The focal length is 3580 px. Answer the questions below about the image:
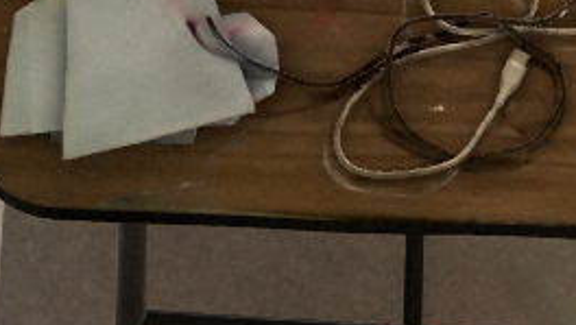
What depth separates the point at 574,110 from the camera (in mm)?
2299

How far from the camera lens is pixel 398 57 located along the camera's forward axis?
7.574 ft

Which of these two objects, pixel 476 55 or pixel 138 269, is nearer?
pixel 476 55

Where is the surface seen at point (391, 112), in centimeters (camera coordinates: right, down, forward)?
(6.6, -3.2, 229.1)

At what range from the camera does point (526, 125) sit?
2292mm

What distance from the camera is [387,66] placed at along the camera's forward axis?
2280mm

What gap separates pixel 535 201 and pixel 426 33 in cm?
13.6

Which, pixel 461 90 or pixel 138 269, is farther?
pixel 138 269

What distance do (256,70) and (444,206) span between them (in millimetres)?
147

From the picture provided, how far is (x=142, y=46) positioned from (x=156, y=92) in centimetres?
3.2

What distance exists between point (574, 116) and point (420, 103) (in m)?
0.100

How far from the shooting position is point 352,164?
2265 mm

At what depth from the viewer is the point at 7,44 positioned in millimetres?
2298

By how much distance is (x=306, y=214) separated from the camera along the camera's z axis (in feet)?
7.403

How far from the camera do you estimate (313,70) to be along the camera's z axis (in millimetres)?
2301

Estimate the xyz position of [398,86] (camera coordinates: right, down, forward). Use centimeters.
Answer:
(7.1, -4.9, 230.0)

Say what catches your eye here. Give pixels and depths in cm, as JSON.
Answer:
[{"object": "white papers", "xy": [145, 11], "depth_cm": 226.7}, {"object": "dark cable", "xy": [489, 155], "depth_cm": 227.1}, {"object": "white usb cable", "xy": [513, 75], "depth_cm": 229.8}]
